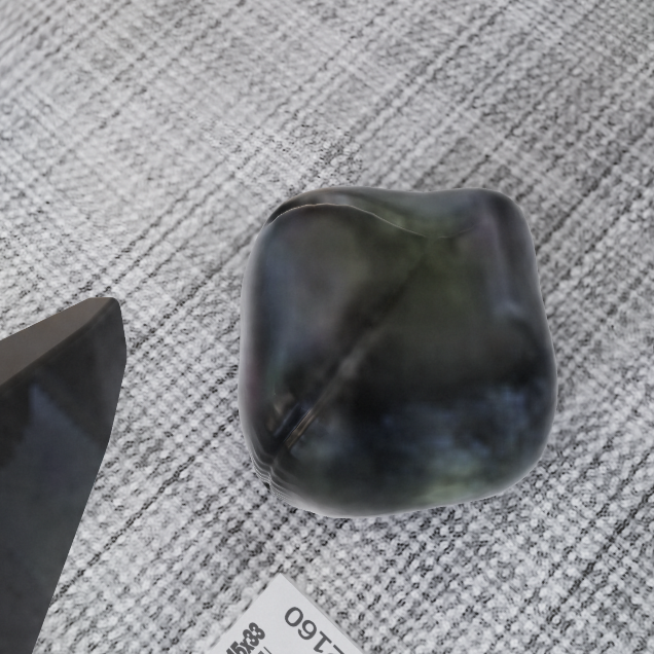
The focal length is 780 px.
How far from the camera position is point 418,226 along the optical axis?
11.5cm

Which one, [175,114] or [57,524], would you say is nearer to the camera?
[57,524]

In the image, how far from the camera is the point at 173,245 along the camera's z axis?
0.172 metres

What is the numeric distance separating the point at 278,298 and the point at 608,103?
0.359 feet

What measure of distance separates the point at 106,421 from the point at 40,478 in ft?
0.061

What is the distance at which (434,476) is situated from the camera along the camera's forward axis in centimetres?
11.3

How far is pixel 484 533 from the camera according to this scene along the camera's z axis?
151 millimetres

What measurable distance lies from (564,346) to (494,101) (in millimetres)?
61

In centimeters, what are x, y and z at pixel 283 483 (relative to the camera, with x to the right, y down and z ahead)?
(-0.7, 2.3, 11.6)

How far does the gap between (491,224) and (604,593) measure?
76 millimetres

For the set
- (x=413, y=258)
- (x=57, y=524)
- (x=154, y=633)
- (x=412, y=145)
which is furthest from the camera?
(x=412, y=145)

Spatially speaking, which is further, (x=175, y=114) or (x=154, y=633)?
(x=175, y=114)

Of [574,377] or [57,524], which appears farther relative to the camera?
[574,377]

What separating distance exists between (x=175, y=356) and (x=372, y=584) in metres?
0.060

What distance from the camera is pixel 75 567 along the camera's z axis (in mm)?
149

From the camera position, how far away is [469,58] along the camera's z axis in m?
0.187

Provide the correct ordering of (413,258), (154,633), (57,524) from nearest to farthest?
(57,524), (413,258), (154,633)

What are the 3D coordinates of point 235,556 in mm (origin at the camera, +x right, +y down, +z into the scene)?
(-18, 44, 149)

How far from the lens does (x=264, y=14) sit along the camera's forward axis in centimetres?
19.2

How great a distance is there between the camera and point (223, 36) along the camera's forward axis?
0.624 feet

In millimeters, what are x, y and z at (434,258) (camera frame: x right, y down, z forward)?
(15, -10, 112)

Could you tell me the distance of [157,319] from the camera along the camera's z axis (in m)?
0.166

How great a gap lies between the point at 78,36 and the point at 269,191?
6.6cm
